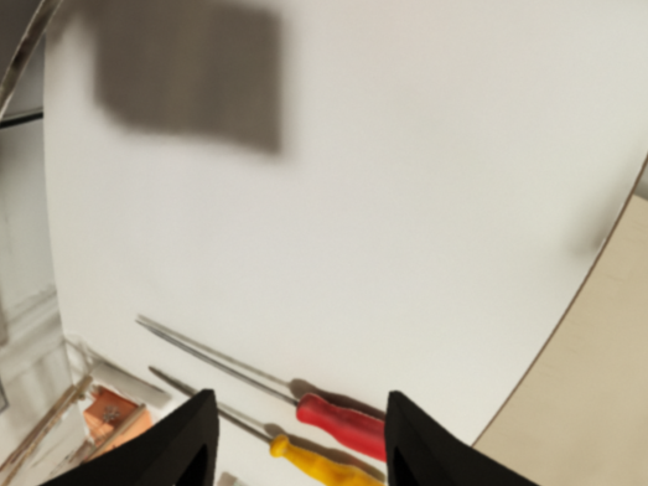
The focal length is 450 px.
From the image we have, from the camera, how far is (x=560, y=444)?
3.437 feet

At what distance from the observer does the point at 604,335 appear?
0.900 m

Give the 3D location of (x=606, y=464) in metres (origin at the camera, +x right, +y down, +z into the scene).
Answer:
(0.830, 0.613, 1.008)

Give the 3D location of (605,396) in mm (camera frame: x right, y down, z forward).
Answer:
(726, 371, 947)

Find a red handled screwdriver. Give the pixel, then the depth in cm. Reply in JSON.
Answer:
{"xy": [342, 424], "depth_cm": 25.0}

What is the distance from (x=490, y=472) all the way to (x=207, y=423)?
2.59 inches

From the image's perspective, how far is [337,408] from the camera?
0.856 feet

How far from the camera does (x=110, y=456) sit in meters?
0.063

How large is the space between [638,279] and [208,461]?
102.7cm

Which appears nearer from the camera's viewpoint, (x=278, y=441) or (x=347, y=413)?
(x=347, y=413)

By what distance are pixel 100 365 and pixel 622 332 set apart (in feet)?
3.430

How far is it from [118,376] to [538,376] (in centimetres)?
99.7

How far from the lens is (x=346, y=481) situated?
26.9 centimetres

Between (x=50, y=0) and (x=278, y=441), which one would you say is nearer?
(x=50, y=0)

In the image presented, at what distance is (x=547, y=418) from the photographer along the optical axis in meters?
1.037

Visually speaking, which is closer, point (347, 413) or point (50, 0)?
point (50, 0)

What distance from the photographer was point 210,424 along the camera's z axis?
0.101m

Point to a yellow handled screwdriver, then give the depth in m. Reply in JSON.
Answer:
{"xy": [332, 476], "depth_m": 0.274}

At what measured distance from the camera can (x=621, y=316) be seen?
0.868m
